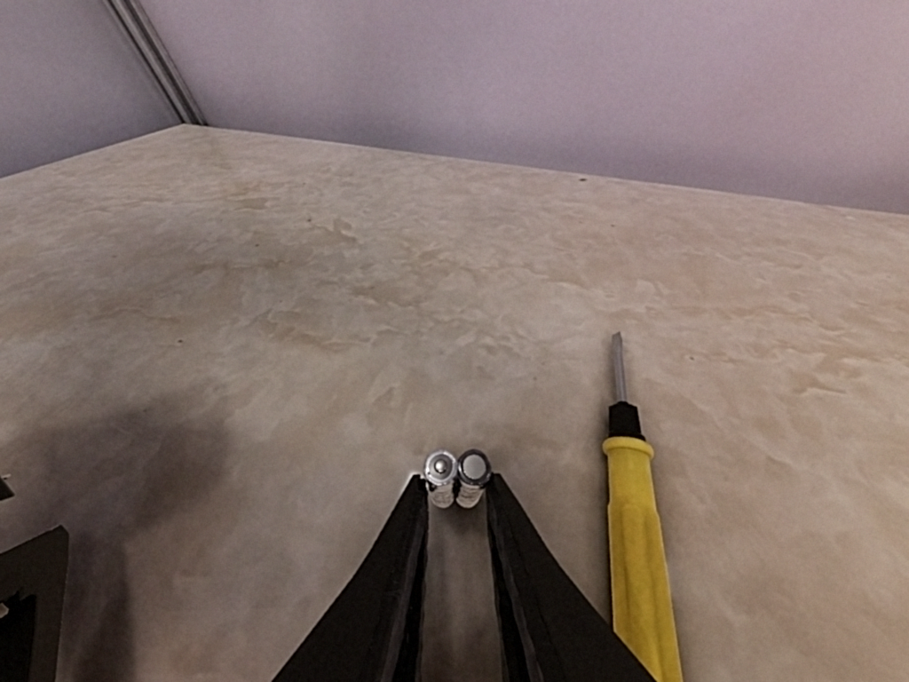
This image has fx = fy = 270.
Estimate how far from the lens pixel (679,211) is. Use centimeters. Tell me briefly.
27.3 cm or so.

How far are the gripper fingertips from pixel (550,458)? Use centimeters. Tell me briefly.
roughly 5.5 cm

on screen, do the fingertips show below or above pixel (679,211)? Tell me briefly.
In the image, the fingertips are below pixel (679,211).

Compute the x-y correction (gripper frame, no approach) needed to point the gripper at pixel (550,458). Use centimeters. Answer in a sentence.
In gripper coordinates, pointing the fingers straight at pixel (550,458) calls for a shift of 4.4 cm to the right and 1.8 cm down.

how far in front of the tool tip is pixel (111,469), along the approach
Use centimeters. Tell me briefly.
2.7 cm more.

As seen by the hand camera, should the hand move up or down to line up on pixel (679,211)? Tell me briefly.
Up, as the camera sees it.

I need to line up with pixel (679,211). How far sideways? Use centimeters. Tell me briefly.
About 22.9 cm to the right.

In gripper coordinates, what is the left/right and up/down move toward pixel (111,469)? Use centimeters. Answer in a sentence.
Go 15.5 cm to the left and 2.0 cm down.

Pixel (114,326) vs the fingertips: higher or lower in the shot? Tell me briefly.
Pixel (114,326) is higher in the shot.

